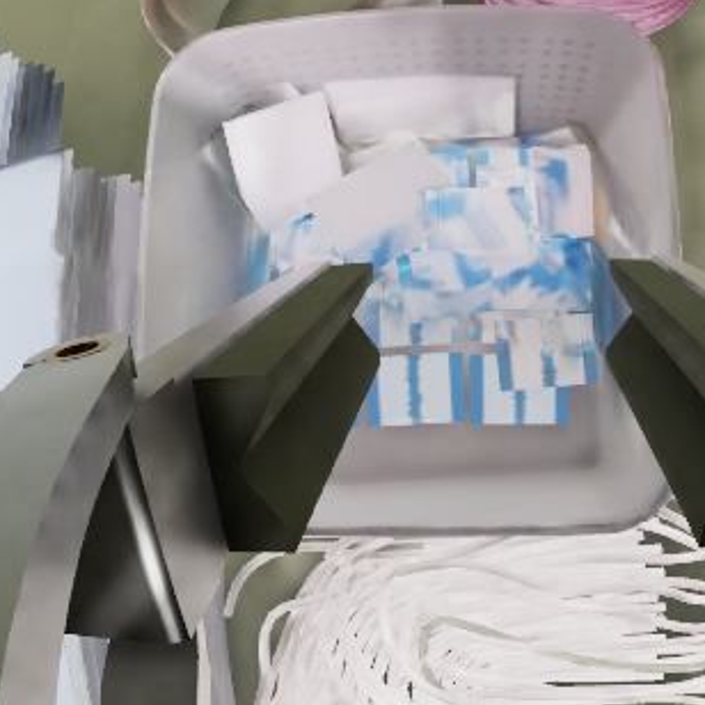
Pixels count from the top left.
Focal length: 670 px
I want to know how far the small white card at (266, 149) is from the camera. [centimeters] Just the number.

20.1

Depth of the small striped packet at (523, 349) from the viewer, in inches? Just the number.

7.9

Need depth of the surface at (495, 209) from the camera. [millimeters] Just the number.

200

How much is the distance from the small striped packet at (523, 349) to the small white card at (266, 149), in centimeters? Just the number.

10.1

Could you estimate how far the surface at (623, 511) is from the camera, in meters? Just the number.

0.145

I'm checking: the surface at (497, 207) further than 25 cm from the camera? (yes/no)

No

